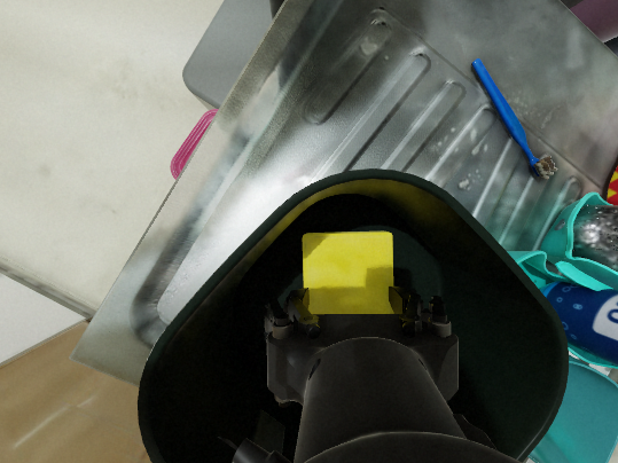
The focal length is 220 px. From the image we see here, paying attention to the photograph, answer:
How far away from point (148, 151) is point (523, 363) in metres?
1.274

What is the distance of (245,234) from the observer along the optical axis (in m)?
0.236

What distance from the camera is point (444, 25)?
213 mm

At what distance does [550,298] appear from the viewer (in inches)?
8.86

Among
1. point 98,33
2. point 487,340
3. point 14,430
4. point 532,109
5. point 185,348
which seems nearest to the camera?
point 185,348

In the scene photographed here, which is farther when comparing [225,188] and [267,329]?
[225,188]

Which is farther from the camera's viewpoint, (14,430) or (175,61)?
(175,61)

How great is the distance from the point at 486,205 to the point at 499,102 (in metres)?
0.111

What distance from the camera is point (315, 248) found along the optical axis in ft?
0.677

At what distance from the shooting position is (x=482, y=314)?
0.189 m

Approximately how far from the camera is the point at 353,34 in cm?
21.3

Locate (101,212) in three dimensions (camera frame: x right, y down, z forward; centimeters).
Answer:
(-86.0, -8.6, 104.9)

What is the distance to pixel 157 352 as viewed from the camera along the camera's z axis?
0.119 metres

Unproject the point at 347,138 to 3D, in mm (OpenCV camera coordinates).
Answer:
(43, -97, 225)

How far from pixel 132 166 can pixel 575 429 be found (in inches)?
54.38

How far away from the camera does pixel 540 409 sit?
0.453ft

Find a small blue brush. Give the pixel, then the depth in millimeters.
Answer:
[495,95], 215 millimeters

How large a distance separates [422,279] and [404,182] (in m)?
0.172
